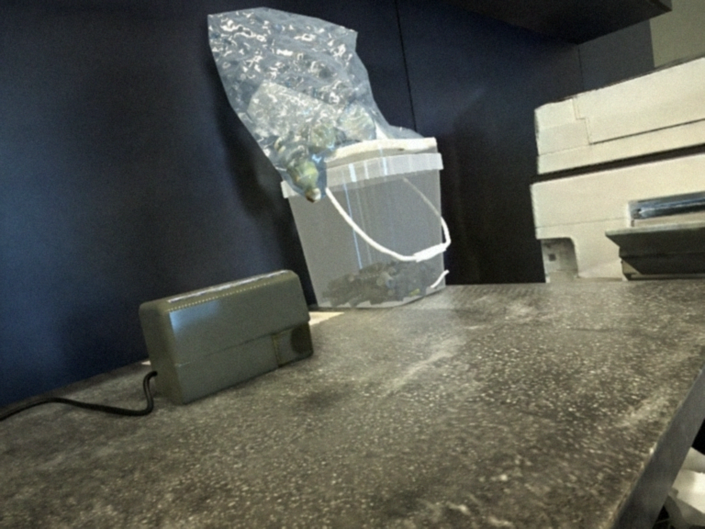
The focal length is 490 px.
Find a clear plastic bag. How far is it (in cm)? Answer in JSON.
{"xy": [300, 92], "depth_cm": 72.9}
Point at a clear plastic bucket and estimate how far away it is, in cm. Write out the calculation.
Location: (379, 194)
Edges: (357, 153), (388, 307)
Size in pixels = √((388 − 357)² + (307 − 153)²) = 157 px
Actual size ≈ 23.4 cm
Depth = focal length × actual size / size in pixels = 490 × 23.4 / 157 = 73.0 cm
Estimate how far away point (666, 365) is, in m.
0.36
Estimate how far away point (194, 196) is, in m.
0.76
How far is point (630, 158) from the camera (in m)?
0.91
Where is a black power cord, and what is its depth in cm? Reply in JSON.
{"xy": [88, 406], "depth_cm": 48.9}
